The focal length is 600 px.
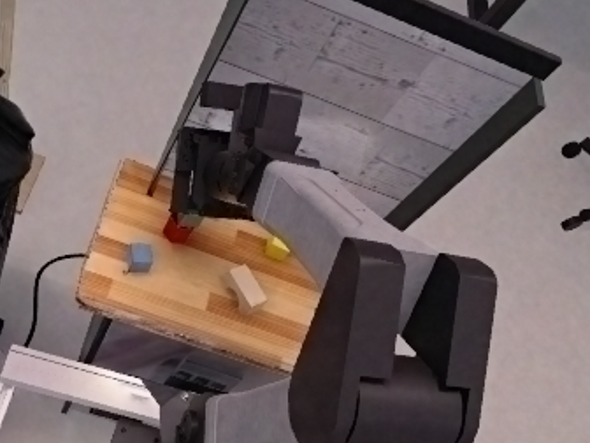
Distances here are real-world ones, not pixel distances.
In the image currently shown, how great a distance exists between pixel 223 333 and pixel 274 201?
13.19 inches

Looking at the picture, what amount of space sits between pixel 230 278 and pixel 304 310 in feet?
0.41

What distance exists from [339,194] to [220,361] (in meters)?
0.45

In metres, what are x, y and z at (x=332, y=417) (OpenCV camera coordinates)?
(0.021, 0.107, 0.328)

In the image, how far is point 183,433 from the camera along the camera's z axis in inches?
22.61

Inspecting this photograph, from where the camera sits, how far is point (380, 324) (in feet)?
1.11

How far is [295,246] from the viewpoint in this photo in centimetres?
45.9

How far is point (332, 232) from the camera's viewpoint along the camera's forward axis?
1.345ft

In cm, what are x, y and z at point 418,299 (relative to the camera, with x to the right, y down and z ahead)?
(7.4, 4.9, 39.0)

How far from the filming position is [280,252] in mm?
874

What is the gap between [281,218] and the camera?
1.600 ft

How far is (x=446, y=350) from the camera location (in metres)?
0.36

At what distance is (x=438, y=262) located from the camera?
381 mm

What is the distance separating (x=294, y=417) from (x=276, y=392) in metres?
0.08

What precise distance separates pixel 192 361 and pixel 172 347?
3.5 centimetres

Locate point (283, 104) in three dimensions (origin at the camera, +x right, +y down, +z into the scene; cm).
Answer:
(-1.3, -11.0, 59.2)

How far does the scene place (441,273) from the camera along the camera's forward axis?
0.38 metres
